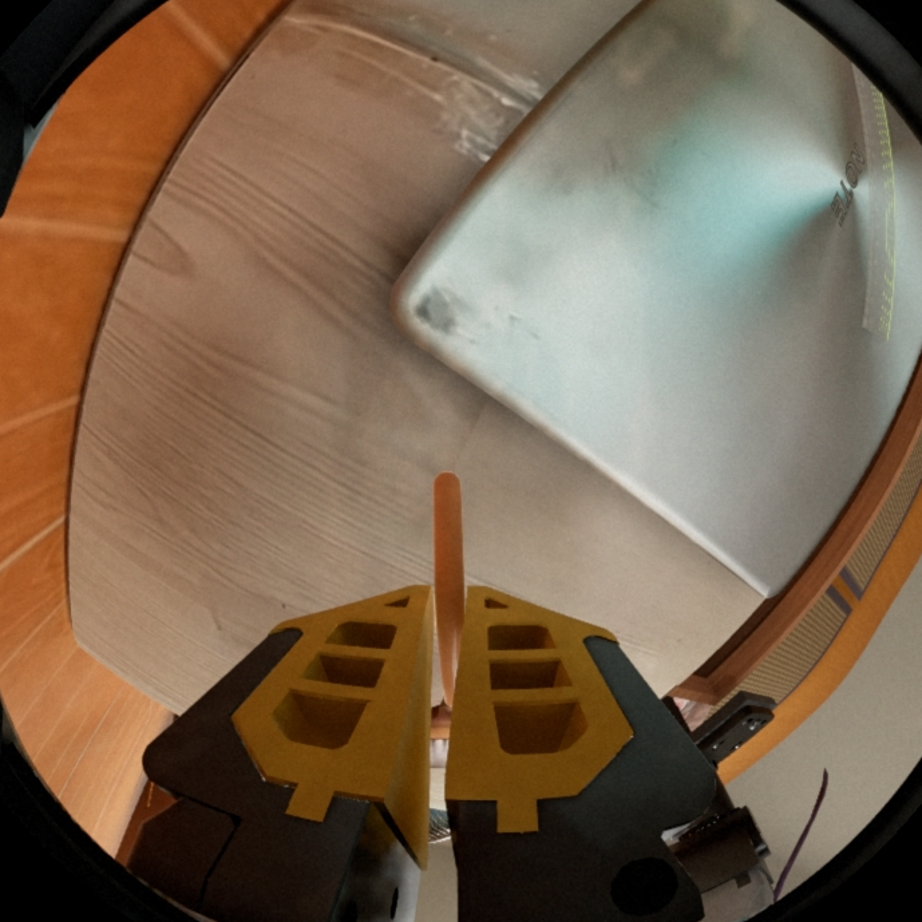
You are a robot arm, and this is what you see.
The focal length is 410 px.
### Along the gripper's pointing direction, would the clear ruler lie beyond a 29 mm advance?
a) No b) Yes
b

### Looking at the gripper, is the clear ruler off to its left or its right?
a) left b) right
b

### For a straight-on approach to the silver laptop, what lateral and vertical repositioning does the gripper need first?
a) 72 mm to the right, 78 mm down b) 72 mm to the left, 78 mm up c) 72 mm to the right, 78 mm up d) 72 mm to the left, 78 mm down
c

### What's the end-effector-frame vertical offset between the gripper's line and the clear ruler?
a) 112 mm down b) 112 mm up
b

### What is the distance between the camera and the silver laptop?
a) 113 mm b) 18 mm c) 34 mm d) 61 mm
a

